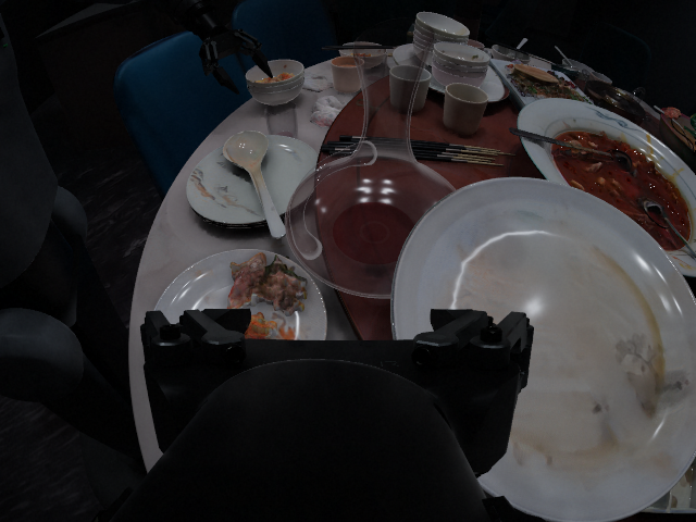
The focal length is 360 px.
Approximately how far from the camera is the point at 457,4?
829 mm

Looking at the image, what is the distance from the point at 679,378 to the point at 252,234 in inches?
20.38

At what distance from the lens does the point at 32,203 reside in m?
0.244

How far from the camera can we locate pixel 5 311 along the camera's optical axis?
24.2 centimetres

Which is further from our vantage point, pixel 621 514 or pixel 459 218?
pixel 459 218

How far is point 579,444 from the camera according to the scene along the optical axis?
19.4cm

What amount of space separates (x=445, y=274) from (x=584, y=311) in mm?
129

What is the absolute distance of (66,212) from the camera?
38.3cm

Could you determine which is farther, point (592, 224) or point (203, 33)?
point (203, 33)

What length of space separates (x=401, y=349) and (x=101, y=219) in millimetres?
1993

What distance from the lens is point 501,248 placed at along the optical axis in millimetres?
301

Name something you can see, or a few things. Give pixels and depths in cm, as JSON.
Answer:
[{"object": "white ladle", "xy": [252, 146], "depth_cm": 56.7}, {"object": "clear glass decanter", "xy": [346, 189], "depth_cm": 32.7}, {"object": "bowl", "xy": [284, 64], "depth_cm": 69.8}]

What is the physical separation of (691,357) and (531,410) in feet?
0.593

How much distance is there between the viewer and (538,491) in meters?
0.168

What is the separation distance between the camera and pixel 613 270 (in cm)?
28.6

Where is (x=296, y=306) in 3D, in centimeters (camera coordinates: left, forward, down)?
(5.7, 39.7, 5.0)

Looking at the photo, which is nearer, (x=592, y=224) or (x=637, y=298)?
(x=637, y=298)

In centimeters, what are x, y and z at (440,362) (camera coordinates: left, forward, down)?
(-2.1, 7.9, 2.3)
